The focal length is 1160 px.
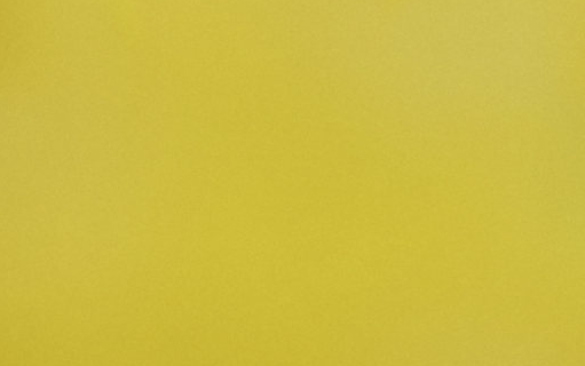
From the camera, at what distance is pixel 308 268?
0.602ft

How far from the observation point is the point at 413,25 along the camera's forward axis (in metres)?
0.172

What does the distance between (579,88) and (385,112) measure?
3.0 cm

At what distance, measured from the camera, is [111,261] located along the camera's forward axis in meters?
0.186

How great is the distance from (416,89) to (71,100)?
5.2cm

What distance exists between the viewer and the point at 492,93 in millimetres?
174

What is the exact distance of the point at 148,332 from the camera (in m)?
0.189

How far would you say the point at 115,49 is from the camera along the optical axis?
177 mm

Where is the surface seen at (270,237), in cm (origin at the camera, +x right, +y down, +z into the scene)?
(-0.3, 0.9, 18.3)

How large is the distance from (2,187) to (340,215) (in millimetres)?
52

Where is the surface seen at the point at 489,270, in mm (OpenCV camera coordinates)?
(31, 14, 181)

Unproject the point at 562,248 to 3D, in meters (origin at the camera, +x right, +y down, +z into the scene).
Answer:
(0.042, 0.010, 0.179)

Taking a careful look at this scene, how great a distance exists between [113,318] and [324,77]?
5.2 centimetres

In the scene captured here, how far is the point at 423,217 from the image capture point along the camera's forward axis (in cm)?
18.0

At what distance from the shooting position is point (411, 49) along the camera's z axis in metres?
0.173

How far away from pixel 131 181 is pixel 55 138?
13 mm

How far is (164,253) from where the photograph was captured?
185mm
